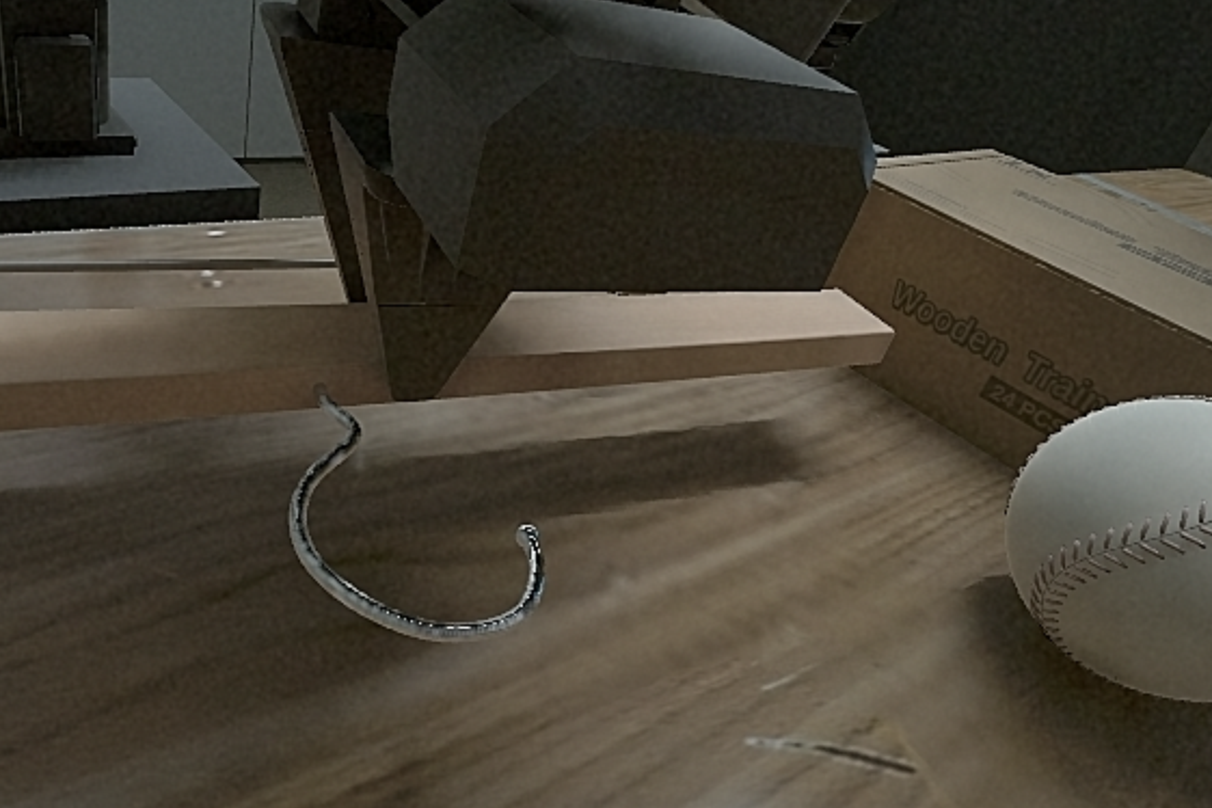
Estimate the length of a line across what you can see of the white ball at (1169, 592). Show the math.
Actual span ≈ 7.2 cm
Opposite edges: (1169, 395), (1169, 701)
Span in pixels = 701 − 395 = 306 px
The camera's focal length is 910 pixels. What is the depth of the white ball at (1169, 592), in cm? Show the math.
Depth = focal length × actual span ÷ span in pixels = 910 × 7.2 ÷ 306 = 21.4 cm
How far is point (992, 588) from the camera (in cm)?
25.9
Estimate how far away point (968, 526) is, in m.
0.283
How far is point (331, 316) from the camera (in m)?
0.220
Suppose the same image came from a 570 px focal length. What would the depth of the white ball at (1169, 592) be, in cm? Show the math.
Depth = focal length × actual span ÷ span in pixels = 570 × 7.2 ÷ 306 = 13.4 cm
